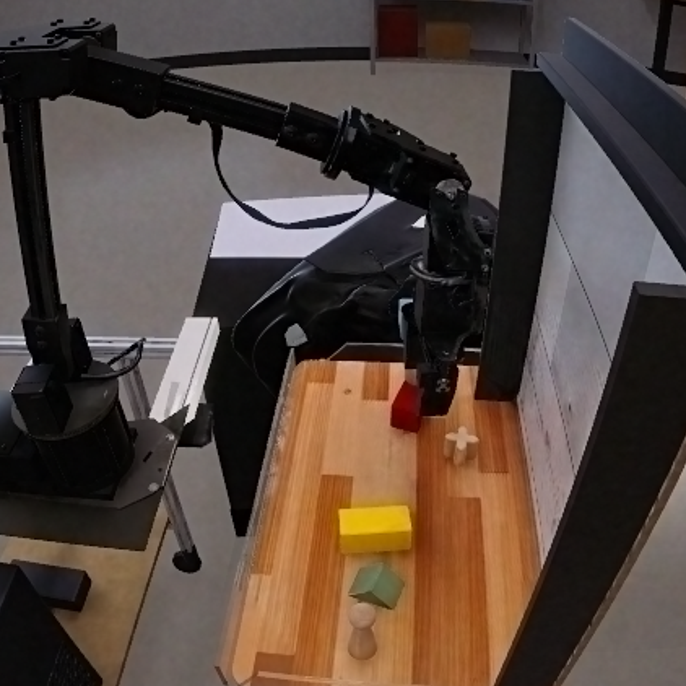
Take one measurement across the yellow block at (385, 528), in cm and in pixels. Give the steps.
True size ≈ 6.0 cm
Edge pixels: (339, 531), (411, 527)
Apparent size = √((411 − 339)² + (531 − 527)²) = 72 px
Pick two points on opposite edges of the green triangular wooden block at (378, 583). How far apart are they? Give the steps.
True size ≈ 3.9 cm
Edge pixels: (356, 576), (401, 591)
Apparent size = √((401 − 356)² + (591 − 576)²) = 47 px
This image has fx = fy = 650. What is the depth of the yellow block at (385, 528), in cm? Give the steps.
Distance = focal length × true size / apparent size = 650 × 6.0 / 72 = 54.2 cm
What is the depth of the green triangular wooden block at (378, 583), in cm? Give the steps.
Distance = focal length × true size / apparent size = 650 × 3.9 / 47 = 53.9 cm
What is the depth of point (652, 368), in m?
0.227
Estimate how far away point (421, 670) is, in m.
0.462
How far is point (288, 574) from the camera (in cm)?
53.4
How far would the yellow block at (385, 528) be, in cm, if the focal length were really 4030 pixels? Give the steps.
Distance = focal length × true size / apparent size = 4030 × 6.0 / 72 = 335.8 cm
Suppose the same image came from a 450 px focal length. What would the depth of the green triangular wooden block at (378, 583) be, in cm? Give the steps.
Distance = focal length × true size / apparent size = 450 × 3.9 / 47 = 37.3 cm
